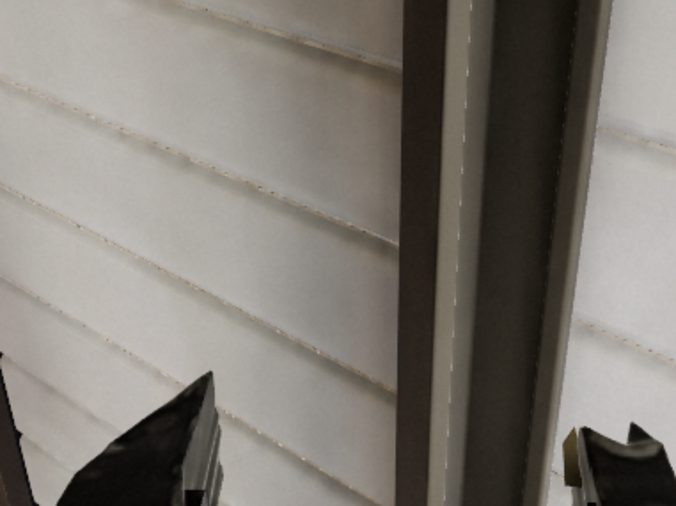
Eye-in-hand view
Question: How far across, left or right, is point (157, 320) from the jaws?
Answer: 4.4 cm to the left.

Question: Tool tip moves 6.5 cm along its heading. Still short of point (126, 421) afterwards?
Answer: Yes.

Question: Based on this wrist cam shot, is point (126, 421) left of where the TCP is now?
Answer: Yes.

Question: After going 5.8 cm forward, am I still short of point (157, 320)?
Answer: Yes.

